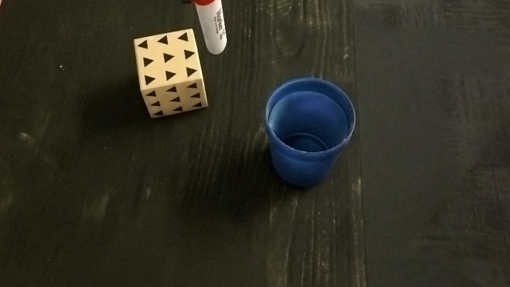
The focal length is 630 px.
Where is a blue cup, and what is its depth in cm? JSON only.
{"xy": [313, 138], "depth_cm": 60.7}
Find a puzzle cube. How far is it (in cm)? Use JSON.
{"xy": [174, 63], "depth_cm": 58.4}
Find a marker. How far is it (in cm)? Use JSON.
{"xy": [218, 37], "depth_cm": 48.7}
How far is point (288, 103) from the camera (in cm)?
56.6
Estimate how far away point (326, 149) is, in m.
0.601
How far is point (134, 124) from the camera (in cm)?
61.6
